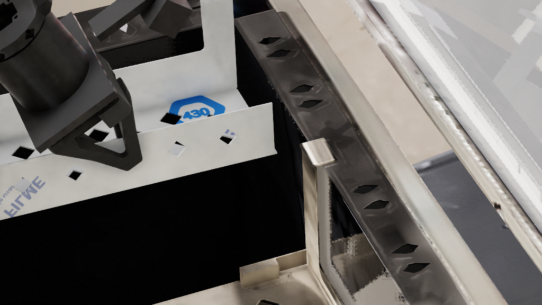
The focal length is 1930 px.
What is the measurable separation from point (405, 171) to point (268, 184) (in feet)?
0.629

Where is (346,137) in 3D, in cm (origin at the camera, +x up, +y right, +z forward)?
(1.1, 5.4, 138.7)

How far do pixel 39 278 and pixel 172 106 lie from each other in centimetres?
21.9

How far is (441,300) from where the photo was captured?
49.34 inches

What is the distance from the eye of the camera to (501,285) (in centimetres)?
225.6

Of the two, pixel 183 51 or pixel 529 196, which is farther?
pixel 183 51

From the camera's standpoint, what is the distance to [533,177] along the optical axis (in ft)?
4.340

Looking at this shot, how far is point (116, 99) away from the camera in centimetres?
128.9

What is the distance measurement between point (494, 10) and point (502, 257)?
3.121 ft

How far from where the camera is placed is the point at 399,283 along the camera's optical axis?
126.7 cm

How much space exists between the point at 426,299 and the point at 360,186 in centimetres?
12.3

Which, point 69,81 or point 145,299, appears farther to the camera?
point 145,299

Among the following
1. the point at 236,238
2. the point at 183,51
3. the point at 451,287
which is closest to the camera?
the point at 451,287

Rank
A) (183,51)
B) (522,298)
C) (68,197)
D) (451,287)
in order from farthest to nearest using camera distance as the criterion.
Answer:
(522,298)
(183,51)
(68,197)
(451,287)

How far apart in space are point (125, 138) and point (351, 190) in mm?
163

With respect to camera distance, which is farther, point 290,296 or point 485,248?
point 485,248

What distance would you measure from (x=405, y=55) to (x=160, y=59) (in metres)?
0.187

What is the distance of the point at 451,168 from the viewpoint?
2.425 m

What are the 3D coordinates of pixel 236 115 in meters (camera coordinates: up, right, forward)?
(0.027, -0.025, 1.393)

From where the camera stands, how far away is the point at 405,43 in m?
1.482

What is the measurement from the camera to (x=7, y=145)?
143.5 centimetres

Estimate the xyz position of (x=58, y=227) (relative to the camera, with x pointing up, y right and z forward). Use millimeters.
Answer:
(-61, -173, 1570)

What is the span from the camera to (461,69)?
1.410 meters
